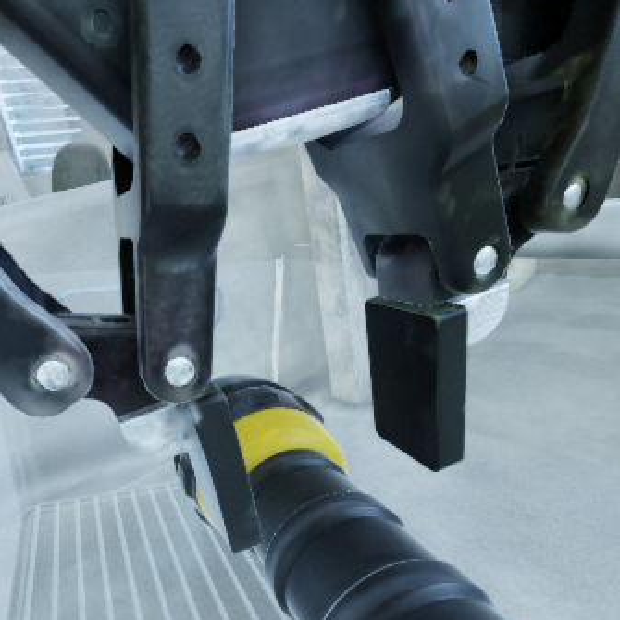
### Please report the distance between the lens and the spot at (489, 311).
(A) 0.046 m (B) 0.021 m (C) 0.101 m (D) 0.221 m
(C) 0.101 m

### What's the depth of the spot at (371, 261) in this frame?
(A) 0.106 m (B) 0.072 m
(A) 0.106 m

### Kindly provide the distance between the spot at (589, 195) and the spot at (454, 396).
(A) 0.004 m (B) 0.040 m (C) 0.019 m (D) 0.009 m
(B) 0.040 m

